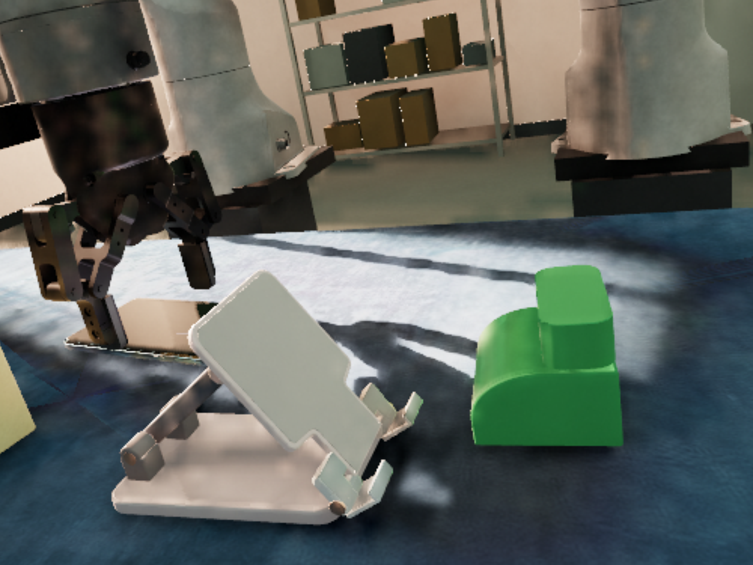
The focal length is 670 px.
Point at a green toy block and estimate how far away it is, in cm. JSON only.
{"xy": [570, 403], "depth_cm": 28.0}
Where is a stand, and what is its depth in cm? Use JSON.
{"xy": [307, 479], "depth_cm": 28.5}
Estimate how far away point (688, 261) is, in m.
0.440
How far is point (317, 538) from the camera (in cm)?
26.3
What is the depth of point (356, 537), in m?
0.260
